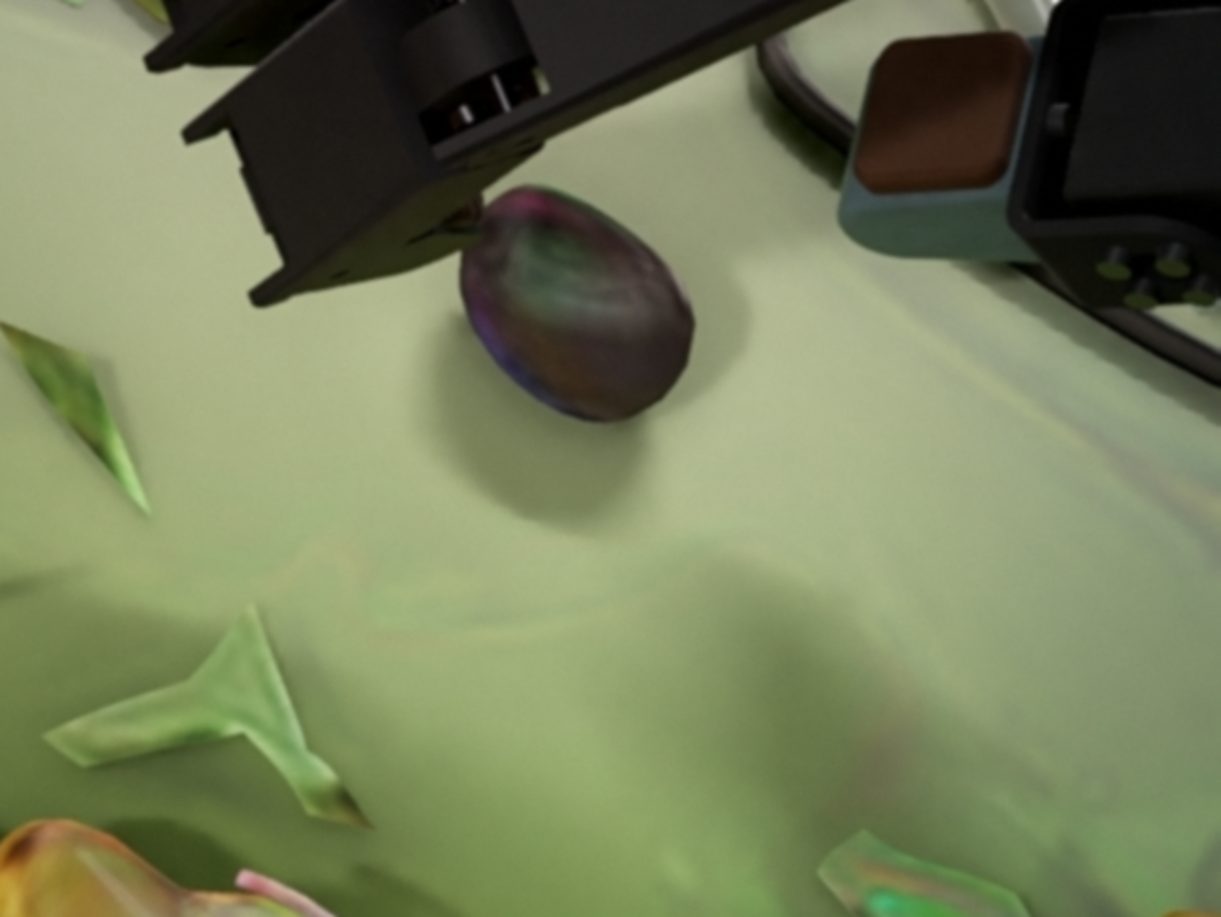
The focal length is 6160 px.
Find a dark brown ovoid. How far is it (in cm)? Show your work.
Position in the image: (560, 265)
Edge pixels: (518, 385), (627, 229)
Size in the image = √((627 - 518)² + (385 - 229)²) = 190 px
Real size ≈ 2.2 cm
Depth = focal length × real size / size in the image = 6160 × 2.2 / 190 = 71.3 cm
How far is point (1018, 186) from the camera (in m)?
0.67
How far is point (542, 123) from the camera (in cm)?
59.0
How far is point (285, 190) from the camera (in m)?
0.63
